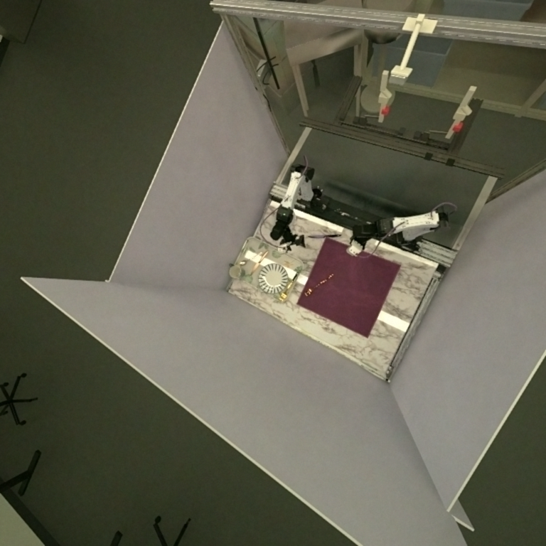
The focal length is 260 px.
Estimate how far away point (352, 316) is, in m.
1.60
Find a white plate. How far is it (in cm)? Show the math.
Position in the image: (271, 278)
Edges: (258, 278), (288, 278)
Apparent size = 288 - 258 = 30 px
Physical size ~ 20.9 cm
Depth = focal length * physical size / apparent size = 260 * 20.9 / 30 = 181.1 cm
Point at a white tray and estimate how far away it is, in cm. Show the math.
Position in the image: (273, 257)
Edges: (238, 255), (295, 283)
Apparent size = sqrt((295 - 238)**2 + (283 - 255)**2) = 64 px
Physical size ~ 45.2 cm
Depth = focal length * physical size / apparent size = 260 * 45.2 / 64 = 183.6 cm
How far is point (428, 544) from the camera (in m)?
0.50
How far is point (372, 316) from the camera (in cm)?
156.9
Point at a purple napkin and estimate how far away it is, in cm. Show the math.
Position in the image: (361, 281)
Edges: (312, 269), (384, 301)
Apparent size = sqrt((384 - 312)**2 + (301 - 269)**2) = 79 px
Physical size ~ 47.4 cm
Depth = focal length * physical size / apparent size = 260 * 47.4 / 79 = 156.0 cm
